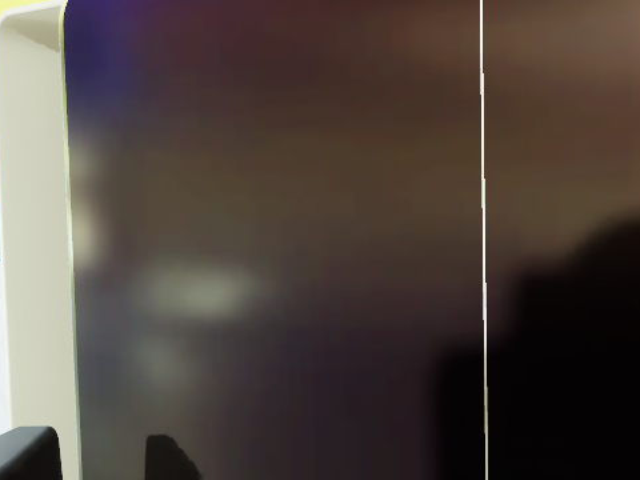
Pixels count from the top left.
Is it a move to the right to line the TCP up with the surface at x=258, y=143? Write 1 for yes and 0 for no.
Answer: 0
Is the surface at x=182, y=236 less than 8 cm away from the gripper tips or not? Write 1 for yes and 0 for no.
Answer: 1
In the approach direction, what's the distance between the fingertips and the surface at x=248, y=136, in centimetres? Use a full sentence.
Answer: The remaining forward travel before the fingers are even with the surface at x=248, y=136 is 2.3 cm.
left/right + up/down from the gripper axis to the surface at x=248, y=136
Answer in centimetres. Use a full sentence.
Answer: In the gripper's frame, pointing the fingers straight at the surface at x=248, y=136 calls for a shift of 2.3 cm to the left and 3.5 cm up.
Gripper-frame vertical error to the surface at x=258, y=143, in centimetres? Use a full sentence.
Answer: The up/down offset of the surface at x=258, y=143 from the tool axis, in gripper coordinates, is 3.4 cm up.
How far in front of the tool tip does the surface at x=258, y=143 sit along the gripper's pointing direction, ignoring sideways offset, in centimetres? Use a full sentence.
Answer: Measured along the approach axis, the fingertips are short of the surface at x=258, y=143 by 2.2 cm.
